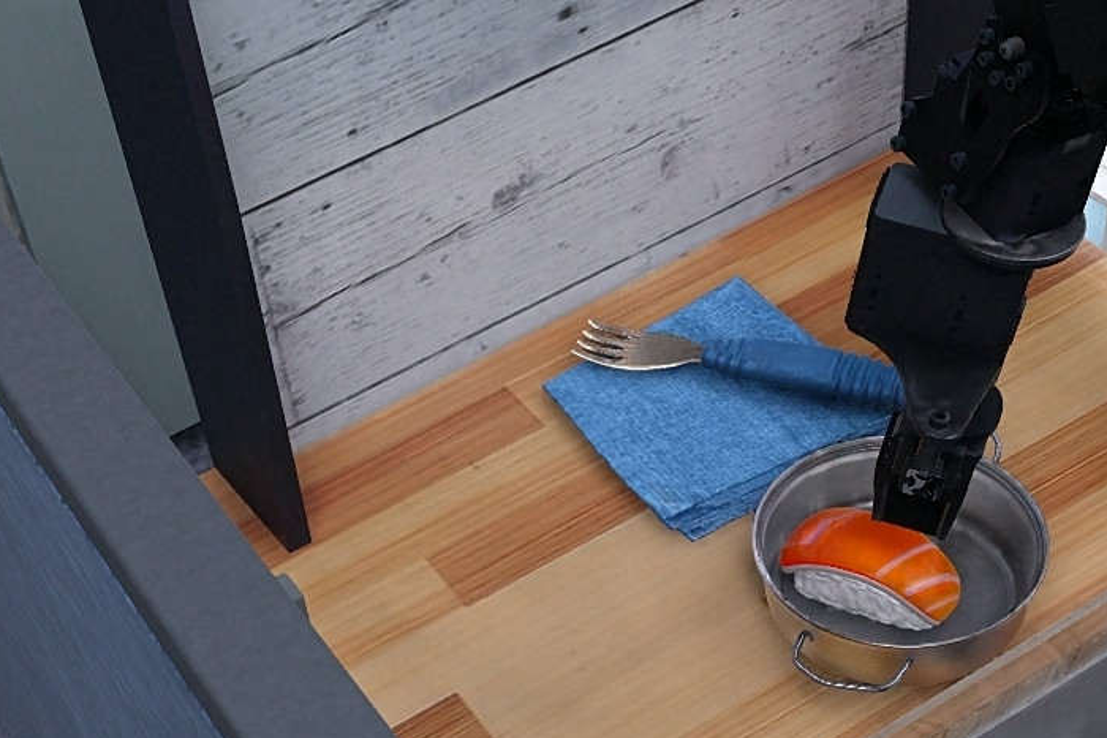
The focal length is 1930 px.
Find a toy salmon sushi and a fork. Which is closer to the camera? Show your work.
Toy salmon sushi: at (853, 561), depth: about 65.9 cm
Fork: at (823, 364), depth: about 74.0 cm
Compare the depths: 65.9 < 74.0
Answer: toy salmon sushi
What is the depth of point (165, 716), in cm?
42.6
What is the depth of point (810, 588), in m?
0.676
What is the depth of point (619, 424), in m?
0.757
